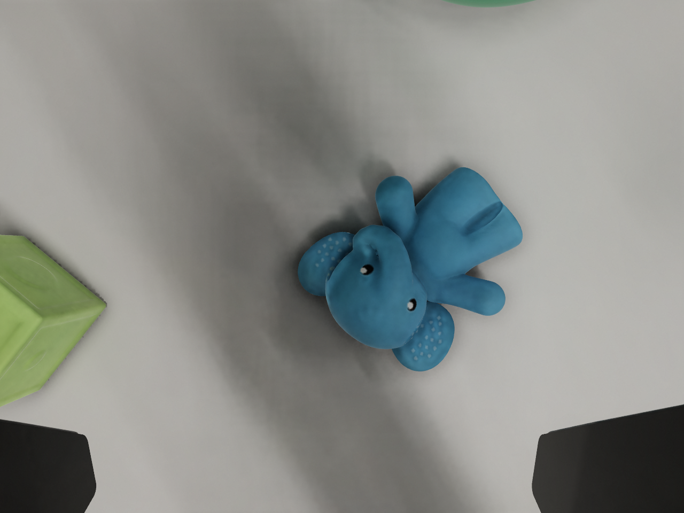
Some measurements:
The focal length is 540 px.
- If you stretched a string from the spot at pixel (363, 74) straight to the light blue toy seen at (366, 277), how long would it be (centimetres)?
- 10.1cm
- If you stretched a string from the spot at pixel (662, 198) straight to the spot at pixel (161, 353), how long would it be (centimetres)?
- 24.8cm
- If you stretched a string from the spot at pixel (134, 54) straight to the spot at pixel (250, 97), how long would it be (centimetres)?
- 6.0cm
- If you stretched a string from the spot at pixel (429, 467) straight to the spot at pixel (281, 48), how long would it be (centimetres)?
- 21.1cm
- How far from the camera would you say the spot at pixel (161, 353) is (centimetres)?
- 25.9cm
